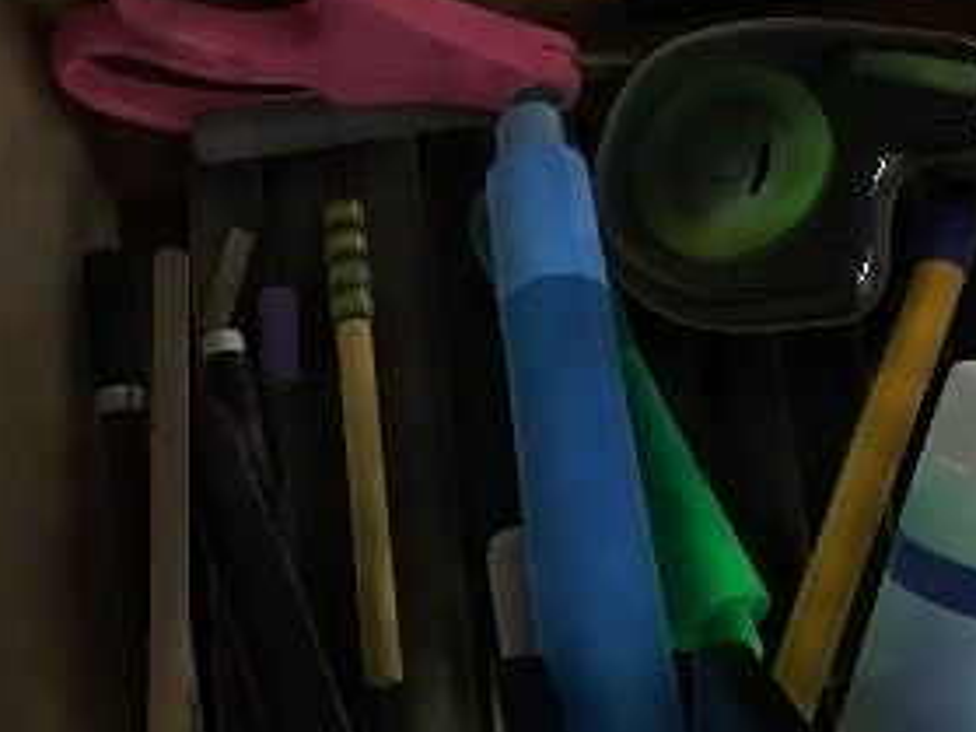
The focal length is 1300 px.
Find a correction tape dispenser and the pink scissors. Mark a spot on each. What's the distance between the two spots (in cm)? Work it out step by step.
Correction tape dispenser: pixel (690, 201), depth: about 20.1 cm
Pink scissors: pixel (369, 33), depth: about 19.9 cm
Offset in the image plane: about 5.6 cm
Depth offset = 20.1 - 19.9 = 0.2 cm
Total distance = sqrt(offset in the image plane^2 + depth offset^2) = sqrt(5.6^2 + 0.2^2) = 5.6 cm
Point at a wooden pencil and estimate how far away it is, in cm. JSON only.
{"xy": [166, 670], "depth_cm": 17.8}
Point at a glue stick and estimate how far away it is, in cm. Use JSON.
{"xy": [918, 691], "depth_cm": 16.2}
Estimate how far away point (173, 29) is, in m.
0.200
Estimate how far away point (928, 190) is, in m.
0.229
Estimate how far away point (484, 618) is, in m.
0.215
